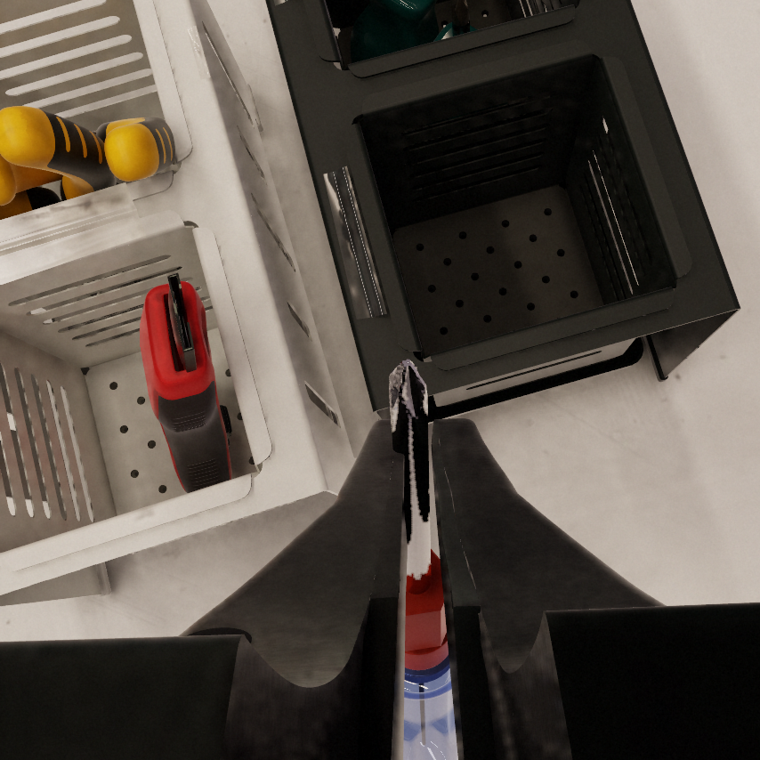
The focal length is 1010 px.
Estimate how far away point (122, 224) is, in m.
0.29
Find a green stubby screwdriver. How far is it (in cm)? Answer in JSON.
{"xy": [383, 22], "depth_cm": 37.9}
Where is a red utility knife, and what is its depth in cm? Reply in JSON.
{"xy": [168, 351], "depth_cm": 25.3}
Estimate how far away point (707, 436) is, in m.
0.41
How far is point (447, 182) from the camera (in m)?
0.38
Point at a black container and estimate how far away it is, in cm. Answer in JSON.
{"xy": [479, 302], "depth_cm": 40.4}
